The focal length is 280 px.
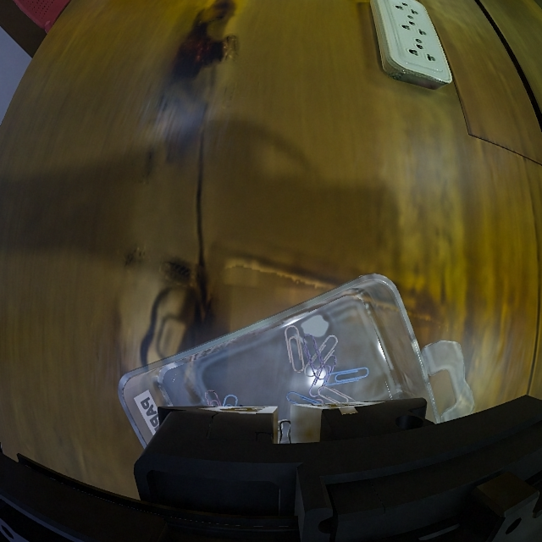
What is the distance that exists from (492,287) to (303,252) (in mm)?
146

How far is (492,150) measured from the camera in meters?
0.166

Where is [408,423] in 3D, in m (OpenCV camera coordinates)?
(0.028, 0.031, 0.046)

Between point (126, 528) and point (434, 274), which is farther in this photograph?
point (434, 274)

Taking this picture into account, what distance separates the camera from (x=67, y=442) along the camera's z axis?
155 mm

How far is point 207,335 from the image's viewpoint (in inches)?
6.31

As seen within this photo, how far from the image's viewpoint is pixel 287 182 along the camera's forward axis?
0.547 ft

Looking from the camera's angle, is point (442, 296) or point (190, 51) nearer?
point (442, 296)

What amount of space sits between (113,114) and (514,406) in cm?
27.3

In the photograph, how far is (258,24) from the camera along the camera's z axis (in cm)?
18.1

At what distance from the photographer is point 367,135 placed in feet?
0.553

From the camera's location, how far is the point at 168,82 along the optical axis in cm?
17.7

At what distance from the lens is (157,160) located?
0.171 metres

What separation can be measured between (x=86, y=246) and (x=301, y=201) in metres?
0.153

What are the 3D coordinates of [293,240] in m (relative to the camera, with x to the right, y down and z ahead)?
(0.013, -0.018, 0.164)

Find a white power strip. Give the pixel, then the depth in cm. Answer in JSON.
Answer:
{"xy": [403, 35], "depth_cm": 15.6}

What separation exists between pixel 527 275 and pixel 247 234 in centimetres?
22.5

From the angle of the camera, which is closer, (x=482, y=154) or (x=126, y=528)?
(x=126, y=528)
